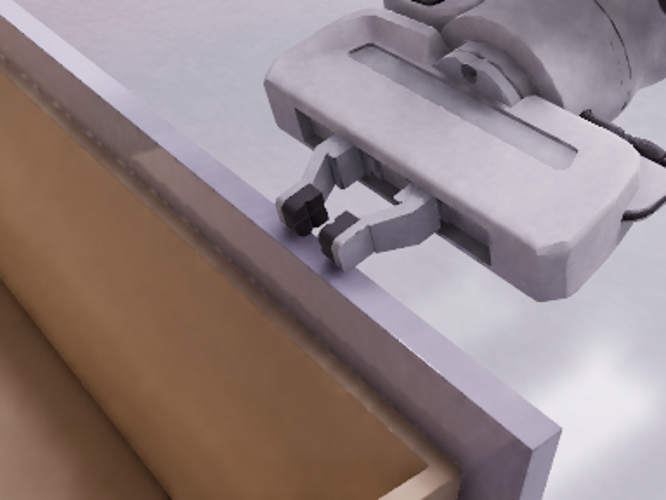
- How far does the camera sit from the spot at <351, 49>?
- 447 millimetres
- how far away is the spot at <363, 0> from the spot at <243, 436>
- 1630 millimetres
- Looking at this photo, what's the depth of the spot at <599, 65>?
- 396 millimetres
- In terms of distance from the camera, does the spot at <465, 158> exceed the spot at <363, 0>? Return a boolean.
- false
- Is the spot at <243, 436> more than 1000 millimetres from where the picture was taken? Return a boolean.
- false
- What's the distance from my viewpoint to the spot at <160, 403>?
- 564 millimetres
